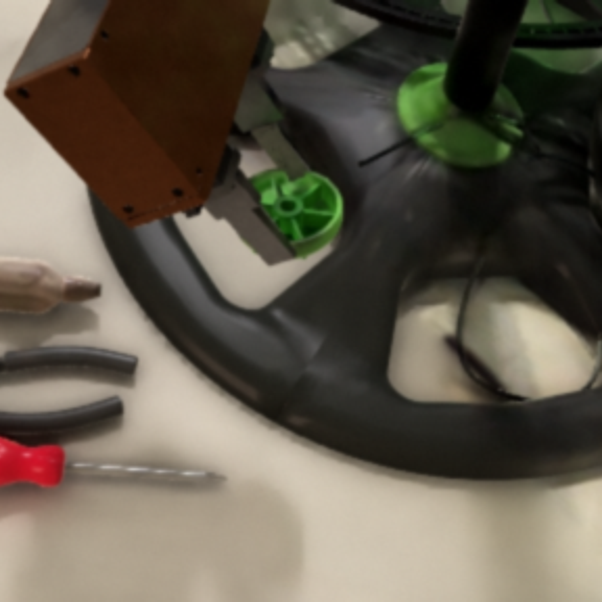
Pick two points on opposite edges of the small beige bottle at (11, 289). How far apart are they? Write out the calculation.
Actual size ≈ 3.2 cm
Edge pixels: (10, 310), (15, 257)
Size in the image = √((15 - 10)² + (310 - 257)²) = 53 px
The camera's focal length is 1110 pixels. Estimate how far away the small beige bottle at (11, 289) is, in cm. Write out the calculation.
Distance = focal length · actual size / size in the image = 1110 · 3.2 / 53 = 67.0 cm
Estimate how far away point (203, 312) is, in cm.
68.7
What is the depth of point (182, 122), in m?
0.468
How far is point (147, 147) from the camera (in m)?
0.450
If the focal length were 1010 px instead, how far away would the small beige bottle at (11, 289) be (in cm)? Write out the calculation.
Distance = focal length · actual size / size in the image = 1010 · 3.2 / 53 = 61.0 cm
